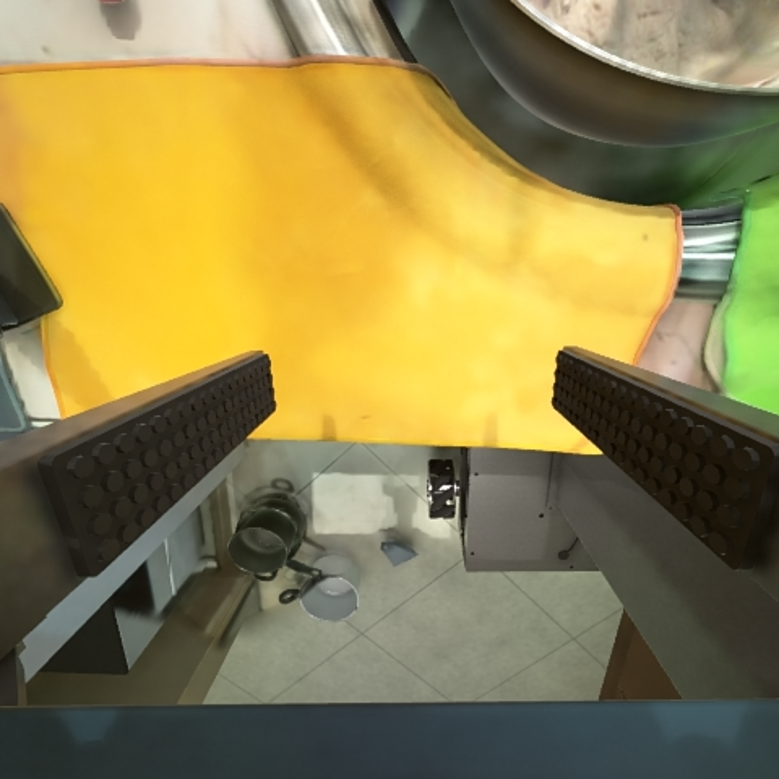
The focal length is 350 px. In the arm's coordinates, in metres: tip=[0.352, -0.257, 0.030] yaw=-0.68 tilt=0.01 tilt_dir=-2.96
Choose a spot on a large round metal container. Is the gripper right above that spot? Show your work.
Large round metal container: pixel (625, 104)
Where the gripper would land: (414, 339)
Offset right in the image ≈ 0.093 m
Offset up in the image ≈ 0.104 m
Image right, in the arm's axes = (cos(yaw), sin(yaw)) = (cos(-0.68), sin(-0.68)) = (0.778, -0.629)
Image up, in the arm's axes = (-sin(yaw), cos(yaw)) = (0.629, 0.778)
Move = offset right · image right + offset up · image up = 0.093 · (0.778, -0.629) + 0.104 · (0.629, 0.778) = (0.138, 0.022) m
Target = tip + move = (0.352, -0.257) + (0.138, 0.022) = (0.490, -0.235) m
Distance to move = √(0.138² + 0.022²) = 0.140 m
Lined up (within 0.02 m)? 0.140 ≥ 0.02, so no
